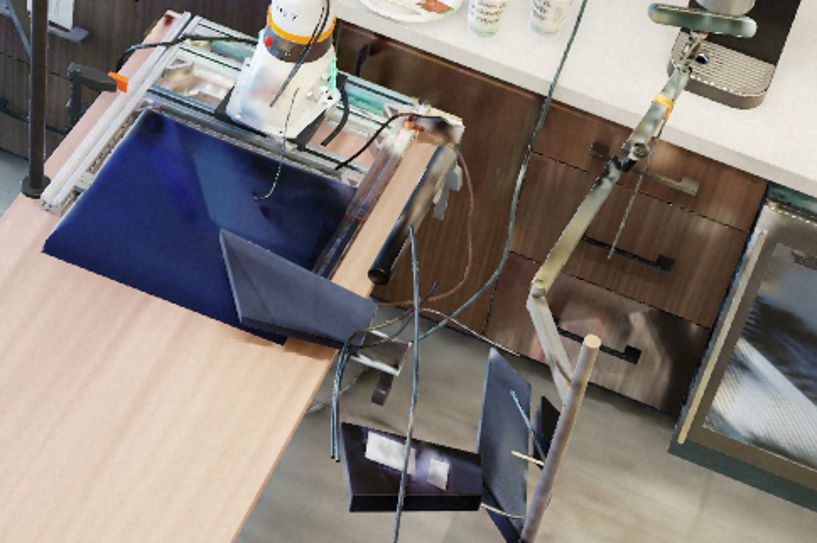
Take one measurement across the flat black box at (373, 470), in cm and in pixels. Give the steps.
True size ≈ 12.6 cm
Endpoints: (373, 428), (373, 512)
Size in pixels = 512 - 428 = 84 px
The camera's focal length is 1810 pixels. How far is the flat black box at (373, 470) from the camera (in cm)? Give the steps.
Distance from the camera = focal length · true size / size in pixels = 1810 · 12.6 / 84 = 271.5 cm
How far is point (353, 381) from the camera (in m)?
3.846
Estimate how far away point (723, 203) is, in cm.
344.9
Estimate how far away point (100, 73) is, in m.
3.195
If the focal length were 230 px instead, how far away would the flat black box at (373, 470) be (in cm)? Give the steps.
Distance from the camera = focal length · true size / size in pixels = 230 · 12.6 / 84 = 34.5 cm
